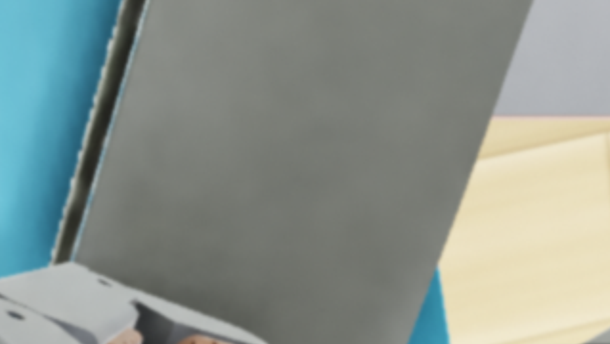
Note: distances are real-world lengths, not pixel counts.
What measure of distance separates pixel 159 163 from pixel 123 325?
0.06 meters

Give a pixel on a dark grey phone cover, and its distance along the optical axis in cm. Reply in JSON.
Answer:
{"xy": [310, 165], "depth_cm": 21.0}

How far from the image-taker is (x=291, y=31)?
201mm

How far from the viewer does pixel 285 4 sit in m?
0.20

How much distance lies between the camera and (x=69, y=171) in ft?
0.73

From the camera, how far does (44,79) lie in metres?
0.22

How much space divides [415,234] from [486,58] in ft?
0.12

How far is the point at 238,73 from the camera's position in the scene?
20.0 centimetres

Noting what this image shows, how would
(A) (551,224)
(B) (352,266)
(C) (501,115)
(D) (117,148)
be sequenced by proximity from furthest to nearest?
(A) (551,224) > (C) (501,115) > (B) (352,266) > (D) (117,148)

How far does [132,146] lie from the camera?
0.648ft

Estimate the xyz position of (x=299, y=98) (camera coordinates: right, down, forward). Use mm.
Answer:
(-1, -13, 205)

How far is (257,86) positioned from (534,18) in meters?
0.56

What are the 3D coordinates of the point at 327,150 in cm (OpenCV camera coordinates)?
(0.4, -0.4, 21.0)

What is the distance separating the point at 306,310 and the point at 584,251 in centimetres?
90.1

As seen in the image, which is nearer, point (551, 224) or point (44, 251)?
point (44, 251)

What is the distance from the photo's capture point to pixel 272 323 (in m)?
0.22

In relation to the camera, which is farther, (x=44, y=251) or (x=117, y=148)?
(x=44, y=251)

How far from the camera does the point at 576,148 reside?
1050 mm
